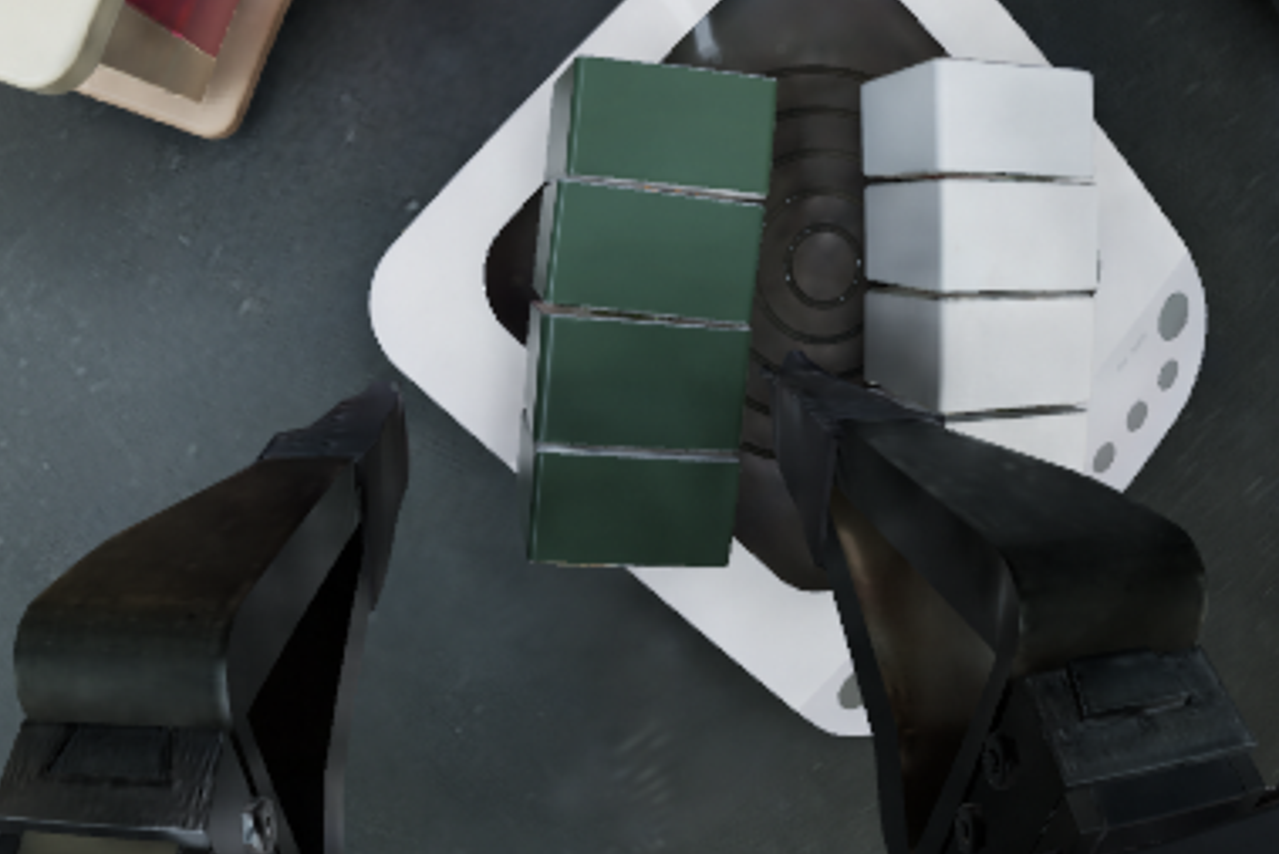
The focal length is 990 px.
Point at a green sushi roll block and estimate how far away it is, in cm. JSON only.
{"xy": [636, 501], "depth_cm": 17.1}
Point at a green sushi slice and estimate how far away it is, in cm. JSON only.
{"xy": [642, 258], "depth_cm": 16.5}
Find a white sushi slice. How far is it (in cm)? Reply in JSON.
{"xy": [960, 359], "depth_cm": 17.4}
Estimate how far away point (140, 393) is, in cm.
22.9
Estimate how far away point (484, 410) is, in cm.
20.5
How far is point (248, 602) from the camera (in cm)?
8.2
